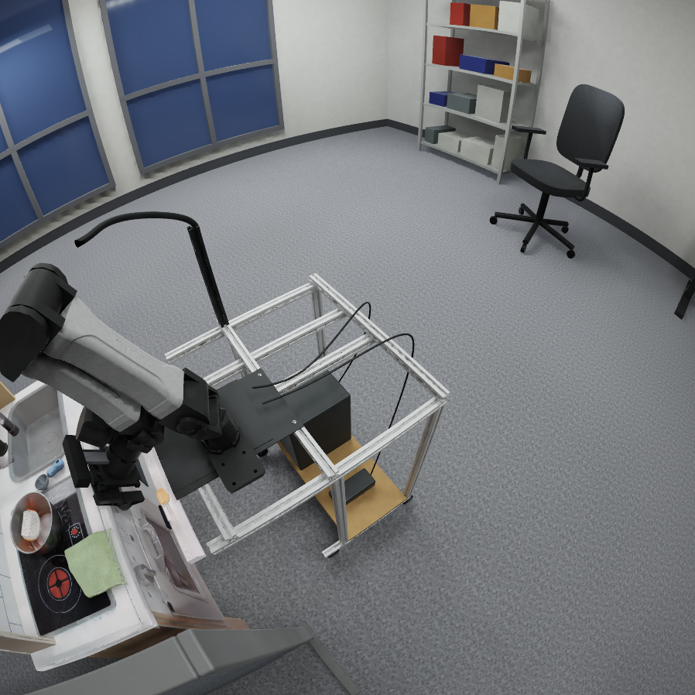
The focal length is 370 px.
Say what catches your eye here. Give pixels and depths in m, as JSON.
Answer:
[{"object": "silver metal bowl", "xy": [53, 527], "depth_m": 0.441}]

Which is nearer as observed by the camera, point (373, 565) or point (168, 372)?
point (168, 372)

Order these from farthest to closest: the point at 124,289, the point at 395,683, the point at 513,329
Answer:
the point at 124,289, the point at 513,329, the point at 395,683

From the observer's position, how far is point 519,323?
5.623ft

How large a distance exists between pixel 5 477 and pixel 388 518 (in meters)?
1.09

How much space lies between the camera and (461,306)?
179.7cm

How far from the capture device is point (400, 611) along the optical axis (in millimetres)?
912

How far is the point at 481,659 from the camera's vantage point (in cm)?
78.1

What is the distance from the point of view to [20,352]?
0.995 feet

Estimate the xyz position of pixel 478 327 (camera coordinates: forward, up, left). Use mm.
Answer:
(1697, 96, -624)

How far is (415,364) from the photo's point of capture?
2.368 feet

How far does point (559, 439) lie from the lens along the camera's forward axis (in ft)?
4.20

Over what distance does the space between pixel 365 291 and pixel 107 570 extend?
5.425 feet

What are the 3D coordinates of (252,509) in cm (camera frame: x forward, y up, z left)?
(114.2, -54.4, 31.8)

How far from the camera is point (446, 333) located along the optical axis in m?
1.67

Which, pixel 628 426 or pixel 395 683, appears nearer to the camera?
pixel 395 683

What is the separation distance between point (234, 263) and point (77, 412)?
62.02 inches

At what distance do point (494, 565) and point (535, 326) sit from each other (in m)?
1.17
